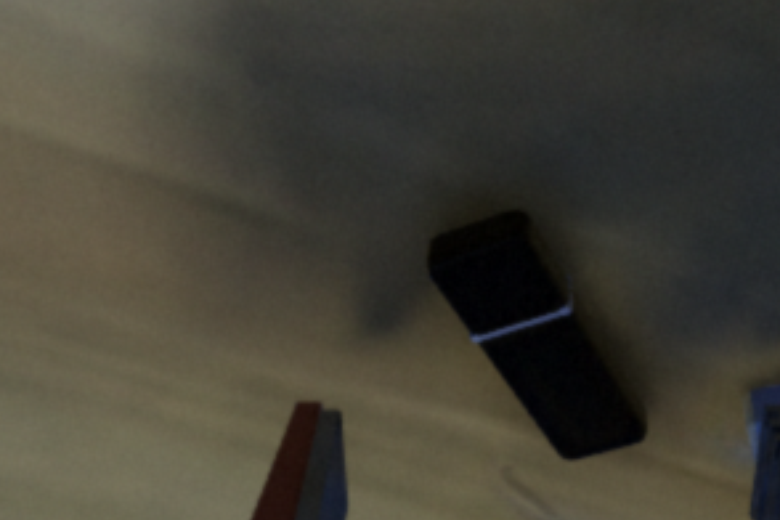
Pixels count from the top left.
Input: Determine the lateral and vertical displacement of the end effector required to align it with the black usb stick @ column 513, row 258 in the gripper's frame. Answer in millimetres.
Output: It's 6 mm left and 26 mm up.
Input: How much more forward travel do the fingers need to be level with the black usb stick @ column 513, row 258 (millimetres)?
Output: About 17 mm, forward only.
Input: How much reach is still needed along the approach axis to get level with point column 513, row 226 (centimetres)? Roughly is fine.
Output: 2 cm or so.
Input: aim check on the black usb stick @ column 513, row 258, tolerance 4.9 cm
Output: Yep
